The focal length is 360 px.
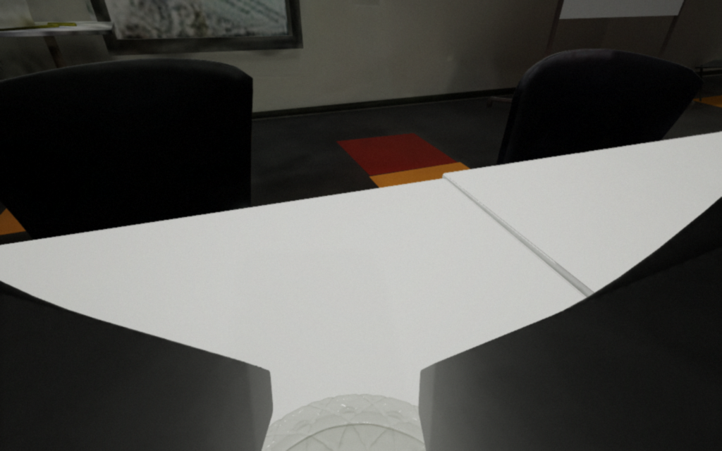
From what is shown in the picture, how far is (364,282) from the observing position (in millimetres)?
260

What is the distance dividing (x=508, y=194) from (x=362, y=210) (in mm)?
154

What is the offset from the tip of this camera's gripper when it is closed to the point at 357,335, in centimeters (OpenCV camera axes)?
(0.2, 2.9, 13.6)

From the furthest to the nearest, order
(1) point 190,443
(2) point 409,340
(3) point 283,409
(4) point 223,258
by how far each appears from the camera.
(4) point 223,258 > (2) point 409,340 > (3) point 283,409 > (1) point 190,443

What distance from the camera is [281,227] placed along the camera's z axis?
32.0 cm

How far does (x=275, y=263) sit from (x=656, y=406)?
27.3cm

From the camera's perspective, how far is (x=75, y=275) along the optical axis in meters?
0.27

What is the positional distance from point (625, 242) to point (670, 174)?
0.19 meters

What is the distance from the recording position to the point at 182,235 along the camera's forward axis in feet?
1.02

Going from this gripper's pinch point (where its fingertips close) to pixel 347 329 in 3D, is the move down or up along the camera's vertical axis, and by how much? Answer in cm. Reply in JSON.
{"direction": "down", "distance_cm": 2.6}

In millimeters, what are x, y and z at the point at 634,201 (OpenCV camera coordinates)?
(272, -24, 360)

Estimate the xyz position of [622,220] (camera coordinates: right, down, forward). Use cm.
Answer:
(23.8, -0.4, 33.0)

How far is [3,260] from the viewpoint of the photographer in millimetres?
282

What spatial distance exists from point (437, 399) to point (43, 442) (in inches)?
2.21

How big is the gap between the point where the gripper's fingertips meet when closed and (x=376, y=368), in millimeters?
124

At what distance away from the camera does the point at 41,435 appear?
2.6 centimetres

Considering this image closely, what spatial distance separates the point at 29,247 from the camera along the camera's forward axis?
0.30 meters

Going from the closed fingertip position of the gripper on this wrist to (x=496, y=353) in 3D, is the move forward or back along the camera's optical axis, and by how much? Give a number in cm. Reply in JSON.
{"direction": "back", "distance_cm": 4.5}

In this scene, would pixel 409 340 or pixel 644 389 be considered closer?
pixel 644 389

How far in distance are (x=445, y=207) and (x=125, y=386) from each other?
33.3cm

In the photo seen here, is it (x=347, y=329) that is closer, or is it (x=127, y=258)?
(x=347, y=329)

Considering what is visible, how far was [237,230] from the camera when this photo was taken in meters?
0.32

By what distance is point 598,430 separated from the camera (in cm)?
2.4

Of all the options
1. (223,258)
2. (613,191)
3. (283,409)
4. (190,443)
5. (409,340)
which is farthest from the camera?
(613,191)

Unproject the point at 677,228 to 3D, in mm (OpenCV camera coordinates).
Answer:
(278, 3, 319)

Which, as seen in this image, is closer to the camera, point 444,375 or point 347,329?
point 444,375

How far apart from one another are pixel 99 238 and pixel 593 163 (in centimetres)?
52.6
